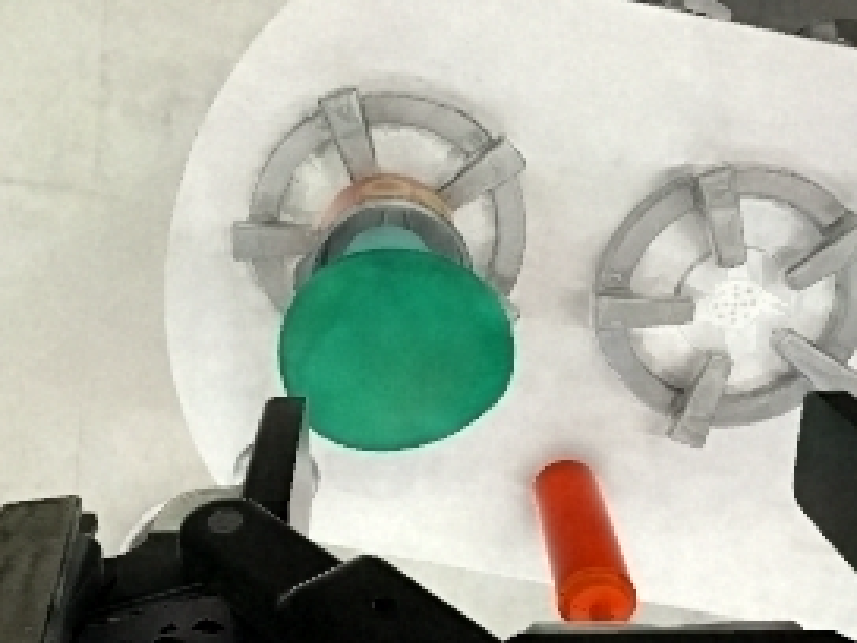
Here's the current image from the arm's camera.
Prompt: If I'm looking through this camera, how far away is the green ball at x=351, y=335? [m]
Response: 0.243

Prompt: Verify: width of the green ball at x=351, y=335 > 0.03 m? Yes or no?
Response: Yes.

